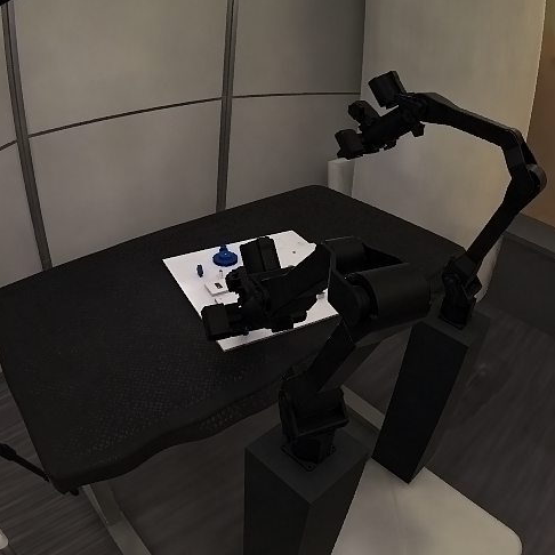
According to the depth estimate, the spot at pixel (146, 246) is 120.0 cm from the camera.
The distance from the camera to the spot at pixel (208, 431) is 73.8 cm.
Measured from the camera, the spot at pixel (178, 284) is 103.8 cm away.
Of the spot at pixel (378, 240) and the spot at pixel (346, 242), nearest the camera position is the spot at pixel (346, 242).
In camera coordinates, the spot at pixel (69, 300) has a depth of 96.8 cm.
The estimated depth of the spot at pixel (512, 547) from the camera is 97.6 cm.
